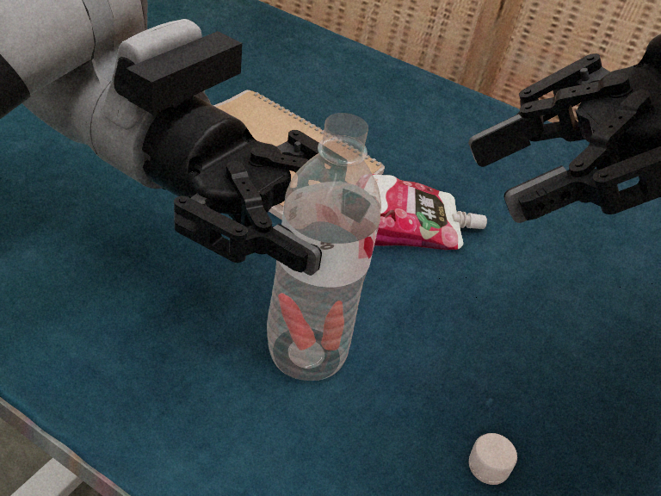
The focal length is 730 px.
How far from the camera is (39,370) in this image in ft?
1.821

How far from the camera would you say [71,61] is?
1.720 feet

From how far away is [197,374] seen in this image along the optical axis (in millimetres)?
573

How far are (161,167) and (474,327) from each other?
0.309 m

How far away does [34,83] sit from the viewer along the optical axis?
1.662 feet

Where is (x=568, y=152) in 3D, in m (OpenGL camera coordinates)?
(0.295, 0.118, -0.903)

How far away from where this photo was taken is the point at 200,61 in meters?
0.514

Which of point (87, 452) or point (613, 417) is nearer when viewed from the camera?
point (87, 452)

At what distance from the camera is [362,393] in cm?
58.2

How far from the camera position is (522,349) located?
0.643m

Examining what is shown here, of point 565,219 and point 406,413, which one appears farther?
point 565,219

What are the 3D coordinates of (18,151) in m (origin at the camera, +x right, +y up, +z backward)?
(-0.323, 0.100, -0.752)

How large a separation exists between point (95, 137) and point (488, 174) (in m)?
0.460

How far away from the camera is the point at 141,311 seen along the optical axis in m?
0.614

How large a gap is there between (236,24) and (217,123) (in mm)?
558

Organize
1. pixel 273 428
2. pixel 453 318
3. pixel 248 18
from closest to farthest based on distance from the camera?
pixel 273 428
pixel 453 318
pixel 248 18

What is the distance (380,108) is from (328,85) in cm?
7.8

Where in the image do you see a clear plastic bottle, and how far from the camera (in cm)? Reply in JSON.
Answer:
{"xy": [323, 212], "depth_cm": 47.0}
